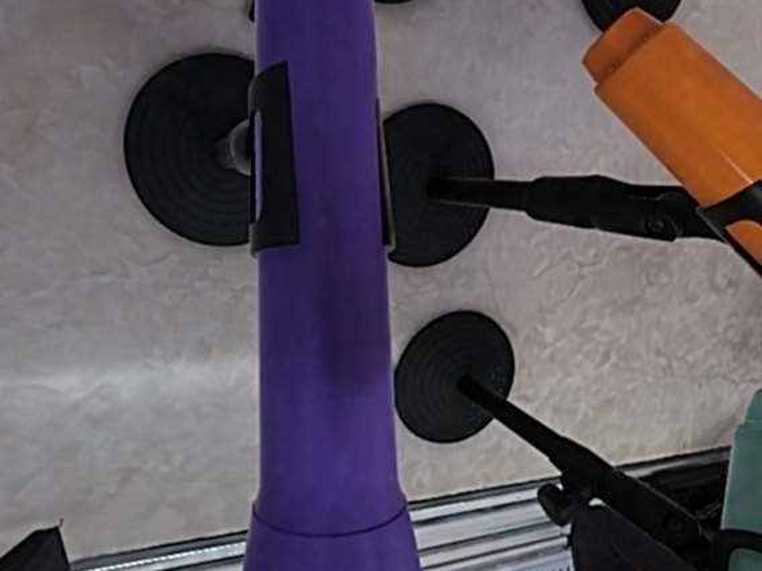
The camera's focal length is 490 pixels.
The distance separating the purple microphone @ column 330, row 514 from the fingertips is 1.1 centimeters.
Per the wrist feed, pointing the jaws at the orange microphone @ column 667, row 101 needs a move up.
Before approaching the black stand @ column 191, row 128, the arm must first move 7.4 centimeters left and 4.3 centimeters up.
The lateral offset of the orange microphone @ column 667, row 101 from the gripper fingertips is 11.0 centimeters right.
